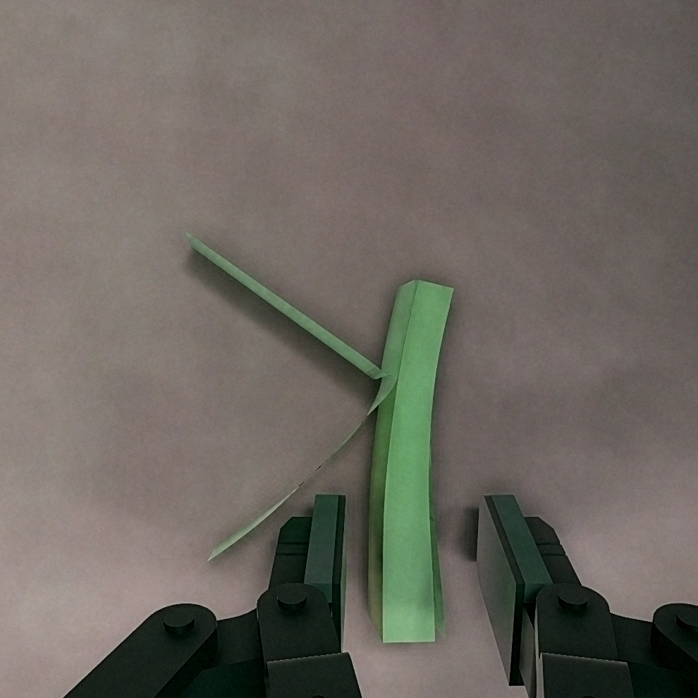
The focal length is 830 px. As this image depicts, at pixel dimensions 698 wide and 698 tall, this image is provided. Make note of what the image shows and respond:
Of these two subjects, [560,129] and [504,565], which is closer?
[504,565]

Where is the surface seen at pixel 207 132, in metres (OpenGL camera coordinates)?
(-0.034, 0.051, -0.197)

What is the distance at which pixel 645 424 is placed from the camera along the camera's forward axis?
19.4 cm

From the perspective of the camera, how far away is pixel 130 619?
0.19 m

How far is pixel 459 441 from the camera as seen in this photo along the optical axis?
0.19 metres

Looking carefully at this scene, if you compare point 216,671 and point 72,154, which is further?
point 72,154

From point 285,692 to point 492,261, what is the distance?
0.377 ft

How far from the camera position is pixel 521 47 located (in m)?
0.20

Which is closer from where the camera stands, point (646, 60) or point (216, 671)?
point (216, 671)

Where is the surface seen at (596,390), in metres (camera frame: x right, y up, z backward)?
(0.058, -0.010, -0.194)

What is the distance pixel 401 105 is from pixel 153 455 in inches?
3.99

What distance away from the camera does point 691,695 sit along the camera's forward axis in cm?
13.2

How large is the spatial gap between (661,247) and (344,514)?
9.8 centimetres

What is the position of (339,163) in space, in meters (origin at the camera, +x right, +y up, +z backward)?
(-0.002, 0.044, -0.197)

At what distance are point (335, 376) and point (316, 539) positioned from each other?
0.04 metres

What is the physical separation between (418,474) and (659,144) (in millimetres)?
98

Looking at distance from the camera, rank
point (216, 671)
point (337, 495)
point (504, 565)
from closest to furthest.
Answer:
point (216, 671)
point (504, 565)
point (337, 495)

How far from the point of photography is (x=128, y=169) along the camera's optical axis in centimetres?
19.7

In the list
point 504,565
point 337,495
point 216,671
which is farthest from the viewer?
point 337,495

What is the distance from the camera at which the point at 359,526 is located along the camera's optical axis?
19.3 cm

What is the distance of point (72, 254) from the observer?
0.20 metres

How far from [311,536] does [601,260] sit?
0.09 meters

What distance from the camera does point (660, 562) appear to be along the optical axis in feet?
0.63
